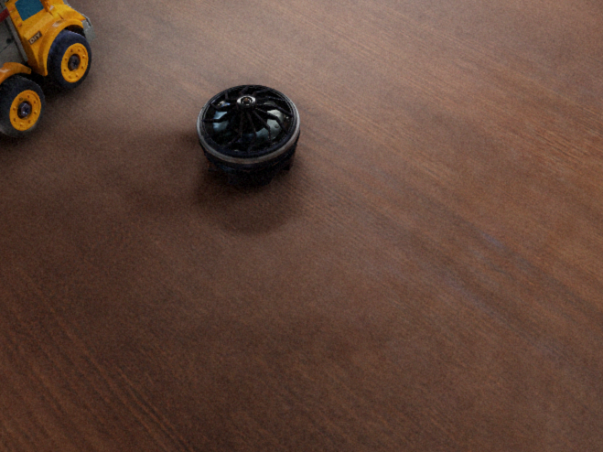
From the look of it, the small black disc at (237, 145) is 0.285 m from the camera.
The vector from pixel (36, 301) to the small black disc at (237, 145) has a length of 0.118 m.
From pixel (316, 429) to pixel (253, 39) it is 0.236 m.
The distance between the lens and pixel (399, 79) is 0.348 m.
